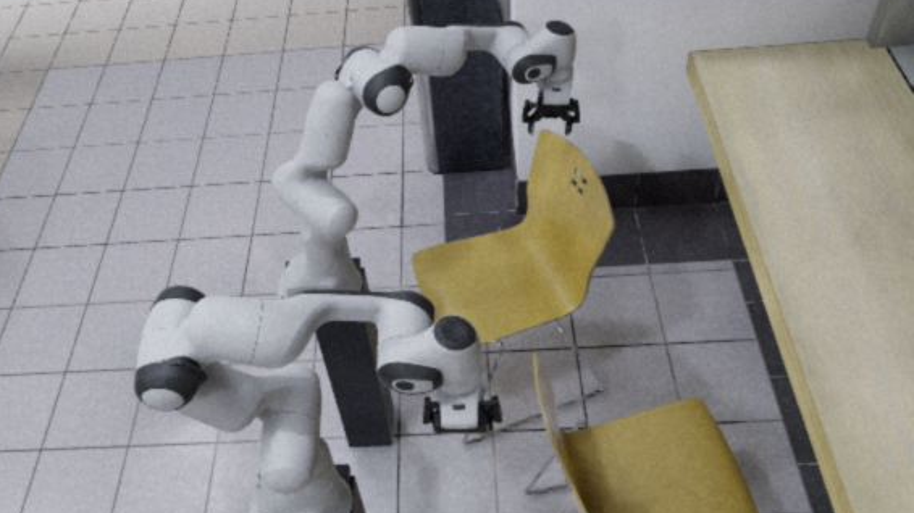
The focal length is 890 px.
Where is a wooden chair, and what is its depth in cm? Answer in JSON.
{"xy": [691, 476], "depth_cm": 220.3}
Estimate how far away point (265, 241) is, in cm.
352.1
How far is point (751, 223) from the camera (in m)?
2.39
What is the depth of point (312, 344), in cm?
315.4
